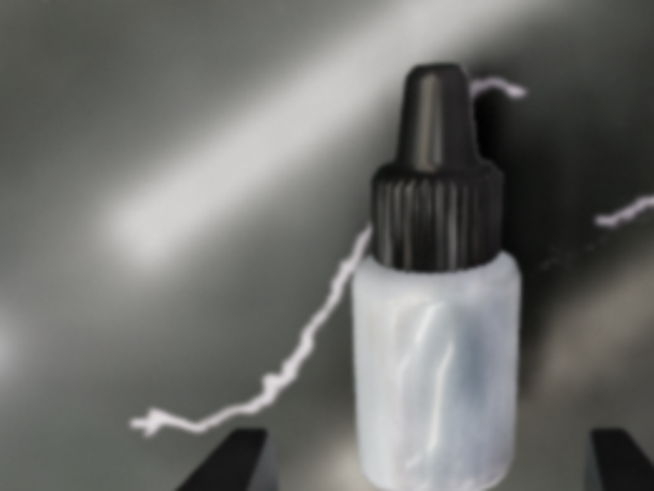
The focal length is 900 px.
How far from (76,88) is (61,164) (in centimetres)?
1.1

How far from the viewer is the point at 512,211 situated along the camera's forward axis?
11.8 cm

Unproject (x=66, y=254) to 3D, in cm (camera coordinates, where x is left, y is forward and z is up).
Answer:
(3.5, 13.0, -0.1)

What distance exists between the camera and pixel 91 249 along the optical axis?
0.424ft

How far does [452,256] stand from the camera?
10.4cm

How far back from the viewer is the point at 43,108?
122mm

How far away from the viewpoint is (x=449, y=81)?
0.100 metres

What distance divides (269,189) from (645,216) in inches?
1.98

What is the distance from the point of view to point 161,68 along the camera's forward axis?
0.386 ft

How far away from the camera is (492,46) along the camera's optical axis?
0.110 metres

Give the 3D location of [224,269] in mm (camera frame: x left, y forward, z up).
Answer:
(14, 128, -3)

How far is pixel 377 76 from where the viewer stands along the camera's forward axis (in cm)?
11.4

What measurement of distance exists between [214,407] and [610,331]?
0.058 meters

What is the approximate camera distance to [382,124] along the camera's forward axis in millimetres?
116

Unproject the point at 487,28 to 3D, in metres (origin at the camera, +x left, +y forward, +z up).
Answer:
(-0.020, 0.109, 0.027)

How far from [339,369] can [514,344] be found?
0.098 ft
